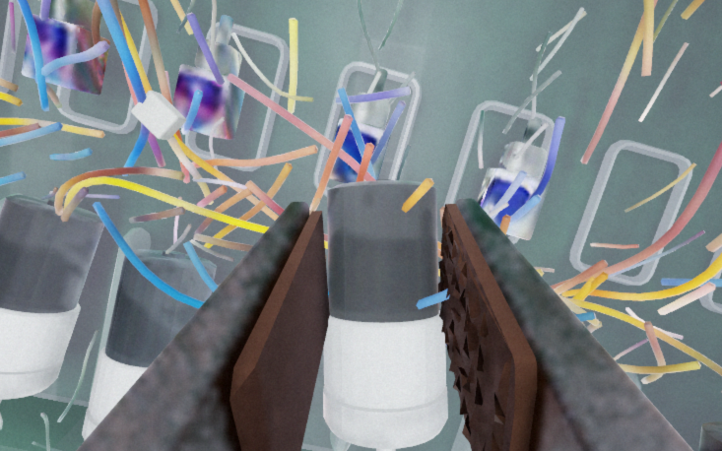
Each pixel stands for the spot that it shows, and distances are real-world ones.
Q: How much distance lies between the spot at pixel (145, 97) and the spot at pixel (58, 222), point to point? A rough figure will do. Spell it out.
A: six centimetres
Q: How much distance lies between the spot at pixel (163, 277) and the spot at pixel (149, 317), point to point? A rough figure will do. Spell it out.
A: one centimetre
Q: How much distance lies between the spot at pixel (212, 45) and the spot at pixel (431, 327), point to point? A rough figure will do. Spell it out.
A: eight centimetres
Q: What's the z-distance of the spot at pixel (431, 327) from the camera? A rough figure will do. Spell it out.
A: nine centimetres
